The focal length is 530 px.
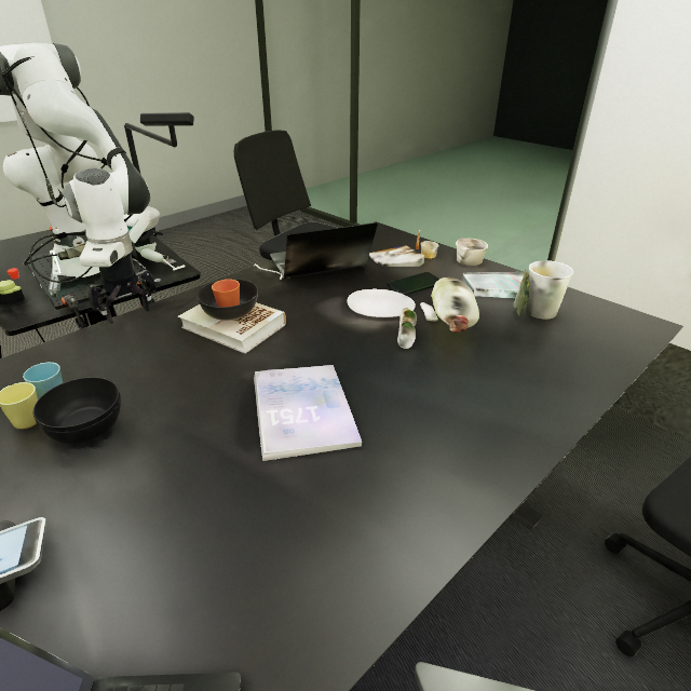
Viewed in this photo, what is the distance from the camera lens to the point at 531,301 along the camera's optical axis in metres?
1.586

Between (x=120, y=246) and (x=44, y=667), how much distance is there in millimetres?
799

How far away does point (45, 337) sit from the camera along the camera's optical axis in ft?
9.384

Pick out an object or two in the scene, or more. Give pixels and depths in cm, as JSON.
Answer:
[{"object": "black bowl", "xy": [80, 437], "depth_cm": 109.9}, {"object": "laptop", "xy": [309, 260], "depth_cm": 177.1}, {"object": "chair", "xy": [259, 168], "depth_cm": 270.1}, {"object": "white plate", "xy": [370, 302], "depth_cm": 167.2}]

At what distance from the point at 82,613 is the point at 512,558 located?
53.17 inches

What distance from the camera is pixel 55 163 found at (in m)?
1.519

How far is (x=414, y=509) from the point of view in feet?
3.281

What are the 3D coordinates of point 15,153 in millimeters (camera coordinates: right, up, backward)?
(-932, 541, -1492)

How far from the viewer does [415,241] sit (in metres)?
2.103

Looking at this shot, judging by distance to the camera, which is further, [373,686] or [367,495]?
[373,686]

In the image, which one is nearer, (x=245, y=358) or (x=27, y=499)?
(x=27, y=499)

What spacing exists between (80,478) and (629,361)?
1358 millimetres

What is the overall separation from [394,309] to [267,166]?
1485mm

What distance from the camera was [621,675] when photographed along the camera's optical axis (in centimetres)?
143.7

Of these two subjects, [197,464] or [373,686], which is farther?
[373,686]

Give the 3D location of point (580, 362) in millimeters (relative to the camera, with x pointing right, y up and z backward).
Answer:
(625, -45, -1405)

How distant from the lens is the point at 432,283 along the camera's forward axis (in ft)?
5.800

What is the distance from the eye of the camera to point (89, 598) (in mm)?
850
